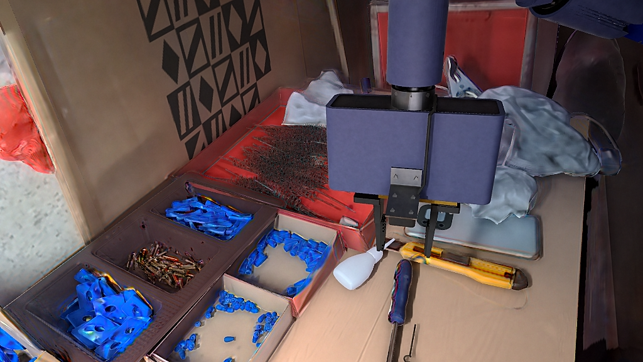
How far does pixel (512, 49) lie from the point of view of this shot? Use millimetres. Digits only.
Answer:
872
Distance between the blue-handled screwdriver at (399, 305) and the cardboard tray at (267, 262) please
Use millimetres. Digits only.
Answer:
181
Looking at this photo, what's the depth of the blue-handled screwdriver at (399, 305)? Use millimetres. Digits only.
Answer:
457
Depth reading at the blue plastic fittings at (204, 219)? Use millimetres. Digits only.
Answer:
600
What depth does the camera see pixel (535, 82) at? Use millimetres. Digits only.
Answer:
975
